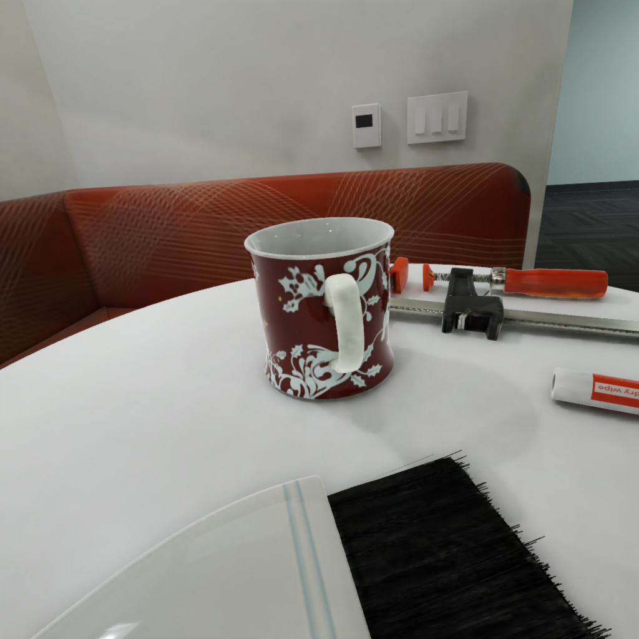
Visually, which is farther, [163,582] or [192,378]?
[192,378]

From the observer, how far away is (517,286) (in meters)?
0.349

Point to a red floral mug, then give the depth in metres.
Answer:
[346,342], 0.177 metres

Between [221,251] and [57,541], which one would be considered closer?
[57,541]

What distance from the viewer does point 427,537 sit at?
0.139 m

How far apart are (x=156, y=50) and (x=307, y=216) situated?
0.777 meters

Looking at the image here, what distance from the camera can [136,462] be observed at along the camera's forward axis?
0.680ft

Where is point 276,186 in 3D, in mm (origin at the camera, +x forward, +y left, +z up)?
(944, 105, 320)

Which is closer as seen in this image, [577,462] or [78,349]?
[577,462]

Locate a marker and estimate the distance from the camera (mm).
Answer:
(575, 391), 211 mm

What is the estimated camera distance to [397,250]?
0.909 m

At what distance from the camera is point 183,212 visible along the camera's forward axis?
3.340 ft

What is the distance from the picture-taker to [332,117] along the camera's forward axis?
1147 millimetres

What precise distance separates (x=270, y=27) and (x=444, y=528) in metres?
1.313

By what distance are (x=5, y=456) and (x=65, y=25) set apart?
5.062 ft

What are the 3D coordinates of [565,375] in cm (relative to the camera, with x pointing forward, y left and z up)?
(21.5, -13.5, -3.1)

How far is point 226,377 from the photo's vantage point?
0.274 metres

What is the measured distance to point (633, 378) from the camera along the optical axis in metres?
0.236

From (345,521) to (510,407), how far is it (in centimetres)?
12.7
